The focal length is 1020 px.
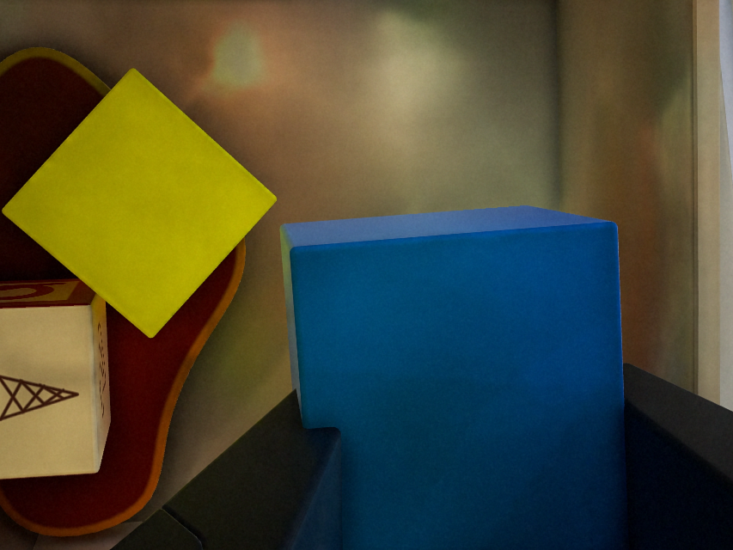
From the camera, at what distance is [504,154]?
207 mm

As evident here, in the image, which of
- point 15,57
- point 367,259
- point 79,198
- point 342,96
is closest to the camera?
point 367,259

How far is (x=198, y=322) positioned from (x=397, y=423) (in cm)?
10.5

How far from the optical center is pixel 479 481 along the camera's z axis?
91 millimetres

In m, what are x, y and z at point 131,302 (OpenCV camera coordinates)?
(-0.036, 0.004, 0.155)

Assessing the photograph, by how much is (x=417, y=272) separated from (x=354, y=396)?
0.012 m

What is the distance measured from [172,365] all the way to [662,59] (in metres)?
0.101

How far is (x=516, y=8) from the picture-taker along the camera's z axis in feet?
0.669

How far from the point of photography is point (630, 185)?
17.6cm

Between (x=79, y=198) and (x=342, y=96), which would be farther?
(x=342, y=96)

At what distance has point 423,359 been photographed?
8.9 centimetres

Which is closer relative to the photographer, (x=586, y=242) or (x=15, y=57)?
(x=586, y=242)

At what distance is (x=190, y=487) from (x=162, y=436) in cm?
11.8

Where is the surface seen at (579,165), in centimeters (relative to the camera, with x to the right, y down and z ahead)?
(4.1, -2.1, 19.8)

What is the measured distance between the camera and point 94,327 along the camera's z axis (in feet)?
0.527

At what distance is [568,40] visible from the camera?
0.656 feet

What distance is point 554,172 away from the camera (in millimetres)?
209

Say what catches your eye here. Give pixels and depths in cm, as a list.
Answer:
- long blue block [452,345]: 8.9 cm
- yellow cube [173,219]: 15.4 cm
